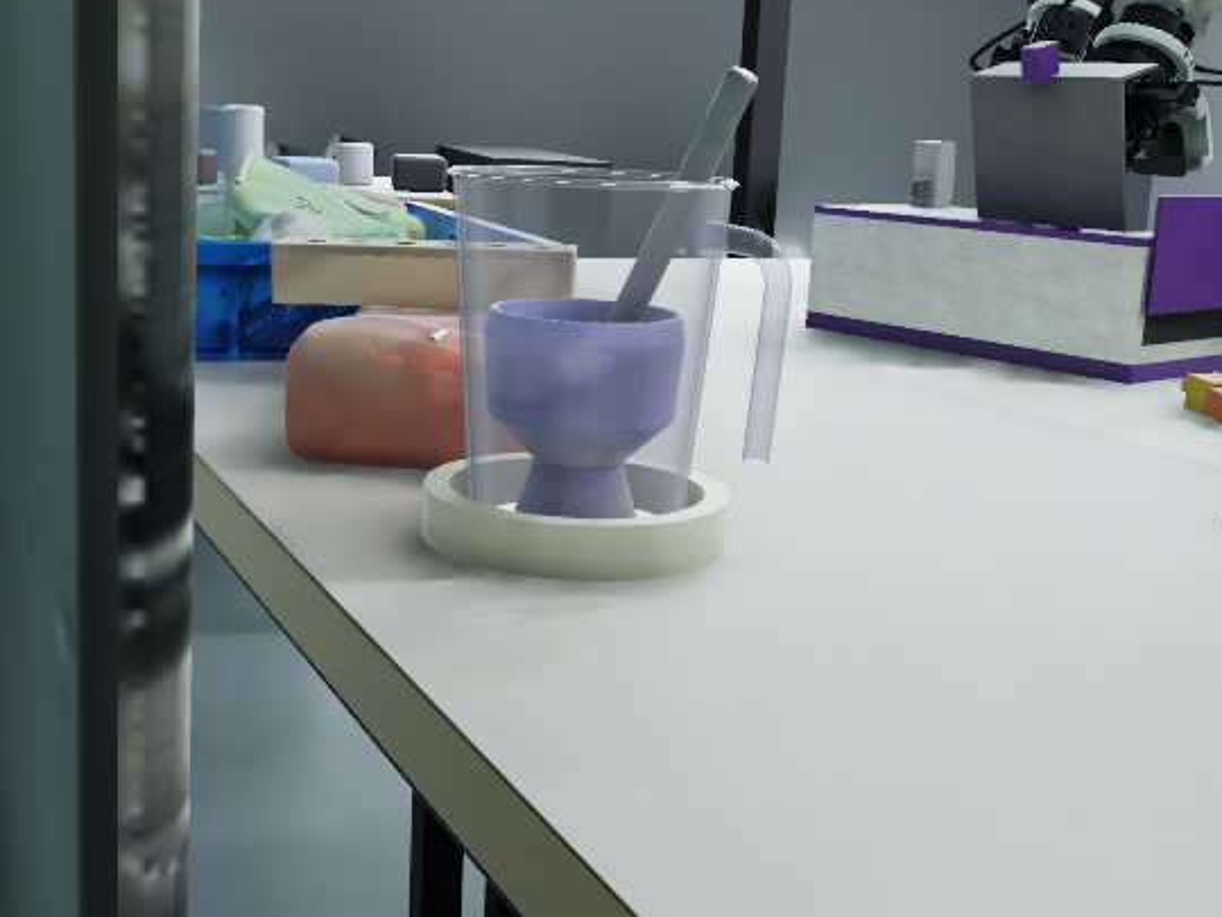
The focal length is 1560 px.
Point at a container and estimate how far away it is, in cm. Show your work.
Pixel: (562, 424)
Edges: (459, 341), (785, 341)
Size in pixels = 785 − 459 = 326 px
Real size ≈ 9.9 cm
Distance from the camera = focal length × real size ÷ size in pixels = 1560 × 9.9 ÷ 326 = 47.4 cm
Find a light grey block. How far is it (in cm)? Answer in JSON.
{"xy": [931, 184], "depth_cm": 103.0}
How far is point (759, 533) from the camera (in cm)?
51.9
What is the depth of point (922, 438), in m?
0.69
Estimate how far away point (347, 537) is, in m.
0.49
